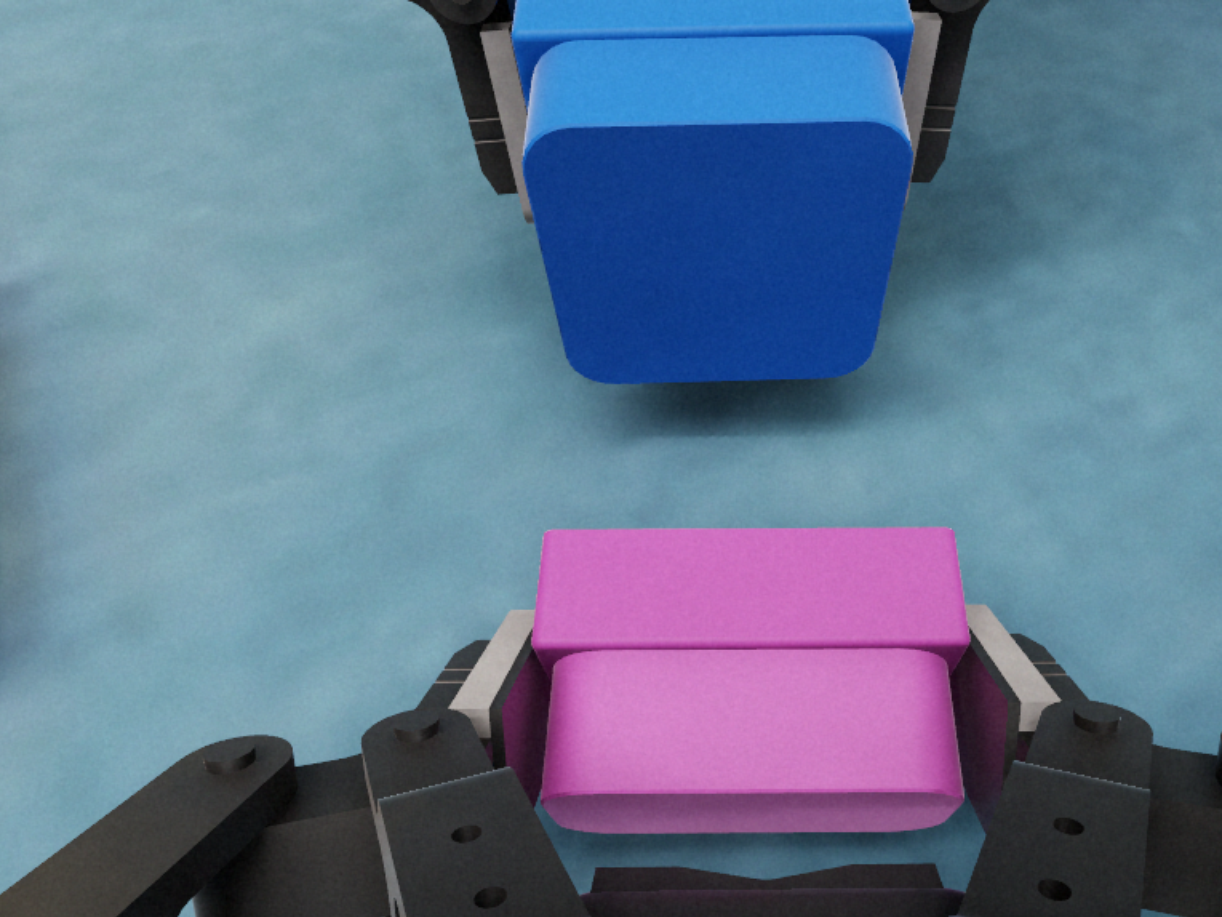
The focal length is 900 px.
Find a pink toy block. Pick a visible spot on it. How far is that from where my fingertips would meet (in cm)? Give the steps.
Where the fingertips would meet: at (748, 666), depth ~ 14.8 cm
Pink toy block: at (826, 620), depth ~ 12.9 cm
Ahead = object depth - fingertip depth = 12.9 - 14.8 = -1.9 cm
Right of the fingertips ~ 1.1 cm
Down from the fingertips ~ -1.0 cm
Distance = sqrt(ahead**2 + right**2 + down**2) = sqrt((-1.9)**2 + 1.1**2 + (-1.0)**2) = 2.4 cm
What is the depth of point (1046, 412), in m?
0.20
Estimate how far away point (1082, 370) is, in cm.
21.1
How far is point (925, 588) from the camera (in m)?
0.13
